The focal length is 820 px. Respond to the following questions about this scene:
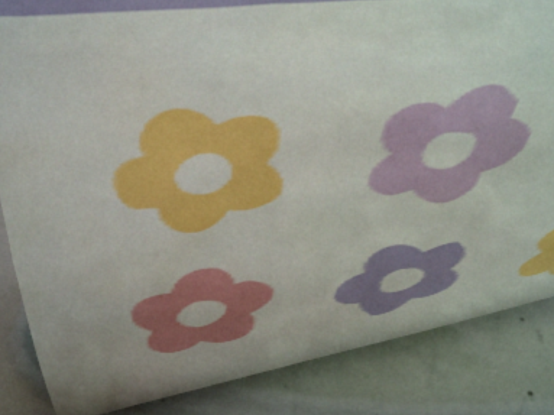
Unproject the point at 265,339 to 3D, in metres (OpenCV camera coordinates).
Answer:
(-0.003, 0.031, 0.193)

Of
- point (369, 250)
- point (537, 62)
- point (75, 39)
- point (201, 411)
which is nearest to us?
point (75, 39)

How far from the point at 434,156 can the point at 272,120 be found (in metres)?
0.034

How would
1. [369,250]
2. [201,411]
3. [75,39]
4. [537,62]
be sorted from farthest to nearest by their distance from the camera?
[201,411] → [369,250] → [537,62] → [75,39]

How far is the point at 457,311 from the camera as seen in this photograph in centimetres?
21.2

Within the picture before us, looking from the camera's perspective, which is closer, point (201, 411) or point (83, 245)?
point (83, 245)

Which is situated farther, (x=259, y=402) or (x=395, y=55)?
(x=259, y=402)

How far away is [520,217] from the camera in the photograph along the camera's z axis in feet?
0.579

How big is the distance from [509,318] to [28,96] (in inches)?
5.90

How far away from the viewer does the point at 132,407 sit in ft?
0.656

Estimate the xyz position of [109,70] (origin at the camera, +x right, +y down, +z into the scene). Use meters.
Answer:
(-0.026, -0.021, 0.125)

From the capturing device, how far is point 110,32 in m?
0.120

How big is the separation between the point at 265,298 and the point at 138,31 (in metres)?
0.076

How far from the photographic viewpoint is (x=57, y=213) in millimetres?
145

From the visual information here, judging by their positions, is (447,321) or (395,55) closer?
(395,55)

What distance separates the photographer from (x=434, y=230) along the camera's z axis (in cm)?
17.3

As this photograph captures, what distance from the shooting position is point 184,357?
18.9 centimetres

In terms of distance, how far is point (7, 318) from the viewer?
21.5cm

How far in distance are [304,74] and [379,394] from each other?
103 mm

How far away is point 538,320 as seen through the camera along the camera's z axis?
225mm

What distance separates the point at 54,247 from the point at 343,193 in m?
0.055

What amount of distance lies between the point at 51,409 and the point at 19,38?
0.110m

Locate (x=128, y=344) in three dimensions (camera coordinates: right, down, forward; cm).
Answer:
(-3.3, 3.0, 17.9)
